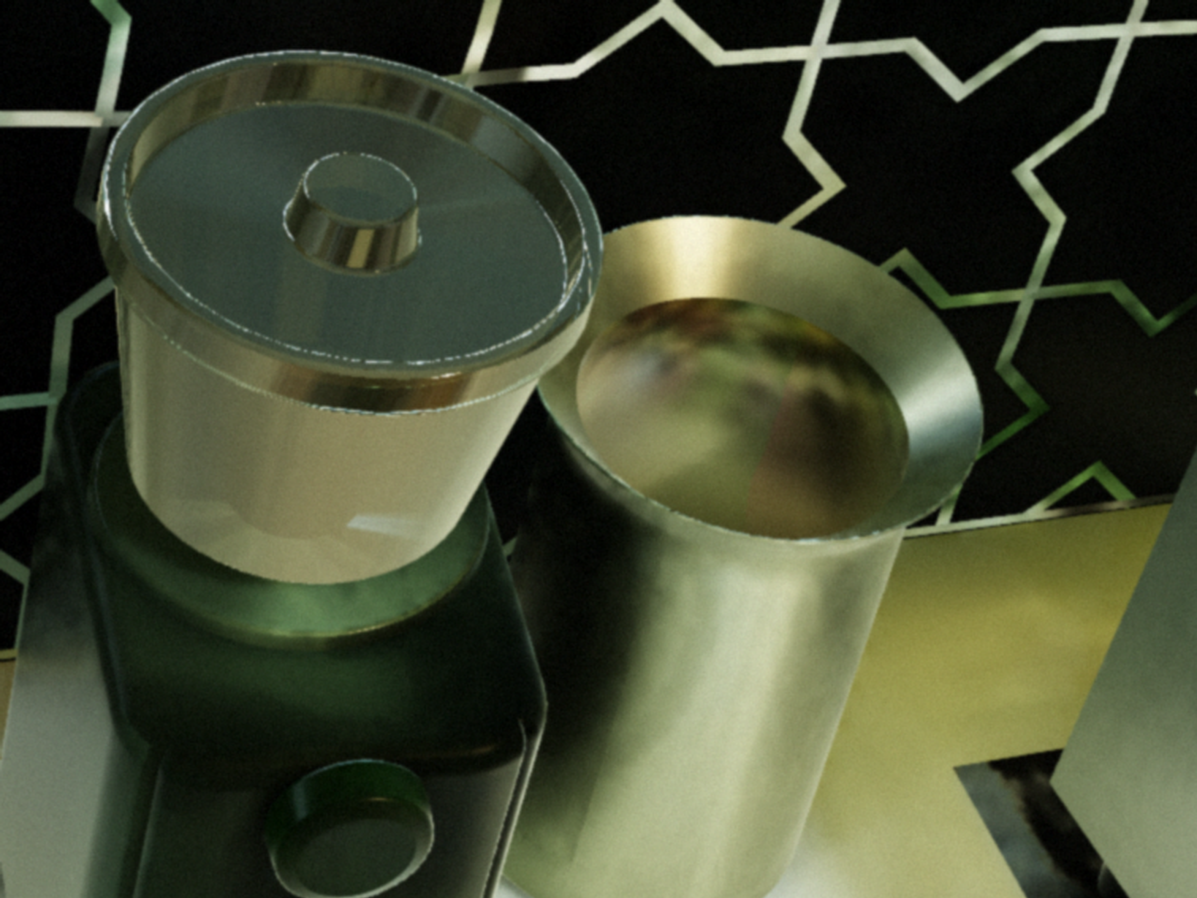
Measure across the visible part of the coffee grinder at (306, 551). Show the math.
True size ≈ 12.9 cm
Edge pixels: (39, 510), (512, 583)
Apparent size = √((512 − 39)² + (583 − 510)²) = 479 px
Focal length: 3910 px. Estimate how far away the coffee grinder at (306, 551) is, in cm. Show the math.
Distance = focal length × true size ÷ apparent size = 3910 × 12.9 ÷ 479 = 105.3 cm
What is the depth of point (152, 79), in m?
1.048
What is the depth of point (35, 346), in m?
1.101
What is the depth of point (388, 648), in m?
0.997
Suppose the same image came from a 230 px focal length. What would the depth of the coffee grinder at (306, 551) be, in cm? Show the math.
Distance = focal length × true size ÷ apparent size = 230 × 12.9 ÷ 479 = 6.2 cm
